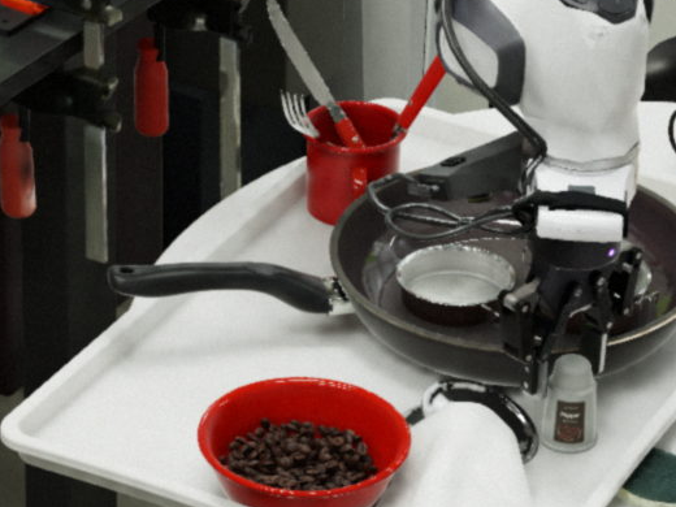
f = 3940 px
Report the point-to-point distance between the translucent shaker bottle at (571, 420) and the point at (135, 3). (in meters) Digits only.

0.55

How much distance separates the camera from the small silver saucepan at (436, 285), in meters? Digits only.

3.28

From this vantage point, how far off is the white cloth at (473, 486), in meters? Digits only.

2.96

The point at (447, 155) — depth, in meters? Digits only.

3.49

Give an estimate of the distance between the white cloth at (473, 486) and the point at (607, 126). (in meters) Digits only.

0.29

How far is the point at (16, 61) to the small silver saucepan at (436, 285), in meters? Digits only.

0.40

